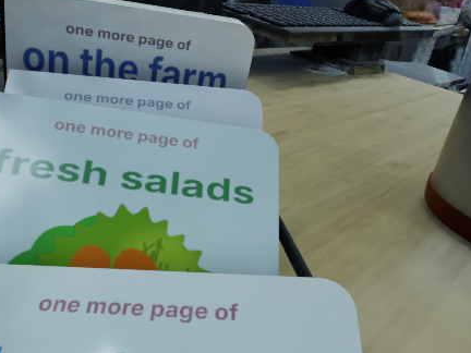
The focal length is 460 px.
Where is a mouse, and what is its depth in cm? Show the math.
Location: (391, 15)
Edge pixels: (346, 2), (403, 16)
Apparent size = sqrt((403 - 346)**2 + (16 - 2)**2) = 59 px
Actual size ~ 8.6 cm
Depth = focal length * actual size / apparent size = 460 * 8.6 / 59 = 67.1 cm
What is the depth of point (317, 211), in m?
0.272
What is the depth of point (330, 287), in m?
0.097
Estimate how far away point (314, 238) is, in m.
0.245
